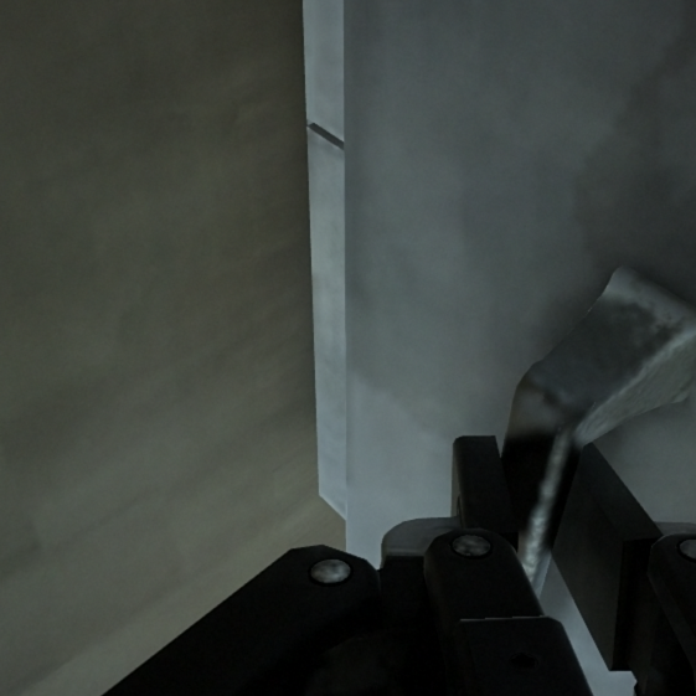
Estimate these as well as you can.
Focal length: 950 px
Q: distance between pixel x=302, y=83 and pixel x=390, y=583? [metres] ~0.874 metres.
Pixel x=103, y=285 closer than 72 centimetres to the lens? No.
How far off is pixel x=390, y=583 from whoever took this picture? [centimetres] ~12.5 centimetres.
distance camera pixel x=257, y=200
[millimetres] ~998 millimetres.
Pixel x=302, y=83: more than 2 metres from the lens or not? No.
